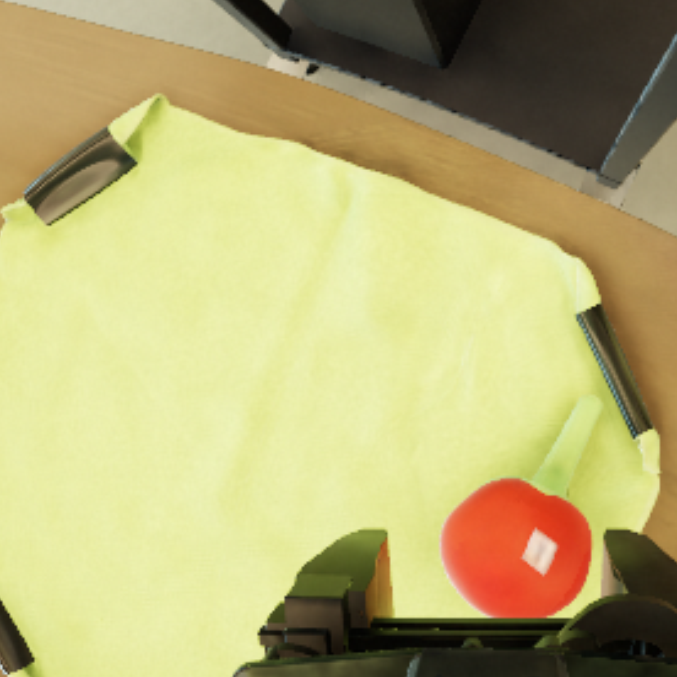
Q: depth from camera for the red toy radish at (516,558)
Reply in plain English.
A: The red toy radish at (516,558) sits about 229mm away.
Q: What's the z-distance of point (508,629) from the camera? Reply in plain English.
A: It's about 151mm away.
Q: Distance from camera to point (246,589): does it exceed 500mm?
A: no
Q: What's the camera's distance to point (526,325)? Reply in plain English.
A: Somewhere near 275mm.
Q: What's the depth to point (523,455)? Reply in plain English.
A: Point (523,455) sits about 278mm away.
